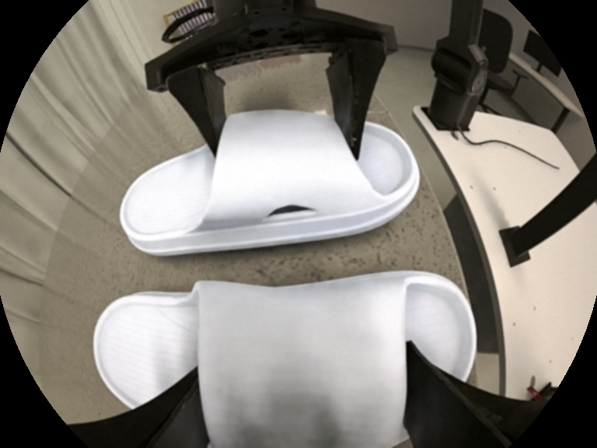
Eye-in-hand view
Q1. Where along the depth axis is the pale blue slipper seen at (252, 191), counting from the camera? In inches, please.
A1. The depth is 3.7 in.

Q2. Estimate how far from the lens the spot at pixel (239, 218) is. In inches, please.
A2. Somewhere near 4.0 in.

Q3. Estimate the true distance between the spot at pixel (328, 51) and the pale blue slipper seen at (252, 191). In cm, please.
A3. Just about 9.7 cm.

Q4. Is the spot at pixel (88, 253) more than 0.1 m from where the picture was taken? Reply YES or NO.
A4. YES

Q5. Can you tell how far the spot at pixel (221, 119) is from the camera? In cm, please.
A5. Around 10.6 cm.

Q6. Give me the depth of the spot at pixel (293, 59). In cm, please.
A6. That's 32.0 cm.

